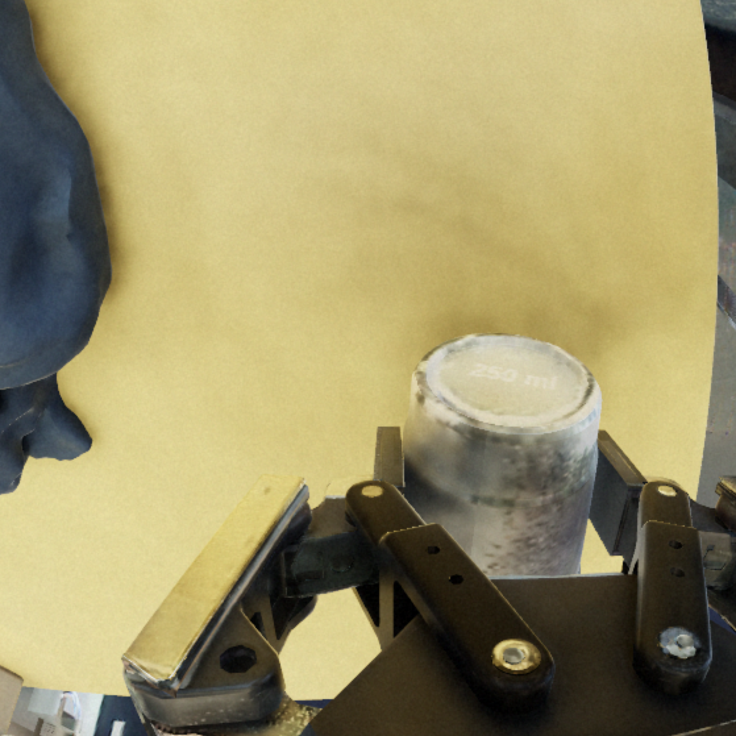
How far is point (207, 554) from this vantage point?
0.088m

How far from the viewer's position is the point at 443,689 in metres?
0.068

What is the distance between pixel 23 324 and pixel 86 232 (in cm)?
3.4

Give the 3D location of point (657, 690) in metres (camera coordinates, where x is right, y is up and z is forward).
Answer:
(0.041, -0.044, 0.062)

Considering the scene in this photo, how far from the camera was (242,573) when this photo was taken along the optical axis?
0.283 feet

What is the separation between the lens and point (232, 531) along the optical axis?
95 mm

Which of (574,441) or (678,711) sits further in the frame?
(574,441)

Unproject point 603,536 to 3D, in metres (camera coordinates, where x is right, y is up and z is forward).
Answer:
(0.063, -0.044, 0.135)

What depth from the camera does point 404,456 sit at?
14.4 centimetres

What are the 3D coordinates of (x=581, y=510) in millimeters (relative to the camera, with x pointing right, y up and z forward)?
(55, -35, 133)

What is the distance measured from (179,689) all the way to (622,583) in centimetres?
7.6

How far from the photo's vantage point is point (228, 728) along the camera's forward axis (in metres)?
0.067

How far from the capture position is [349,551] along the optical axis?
0.114m

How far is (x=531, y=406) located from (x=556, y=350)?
2.6cm

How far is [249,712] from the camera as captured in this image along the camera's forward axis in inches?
2.64

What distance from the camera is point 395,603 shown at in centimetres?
9.5

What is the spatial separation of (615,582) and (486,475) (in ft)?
0.133

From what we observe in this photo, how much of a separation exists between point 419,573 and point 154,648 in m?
0.043

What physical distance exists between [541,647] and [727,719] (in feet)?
0.101
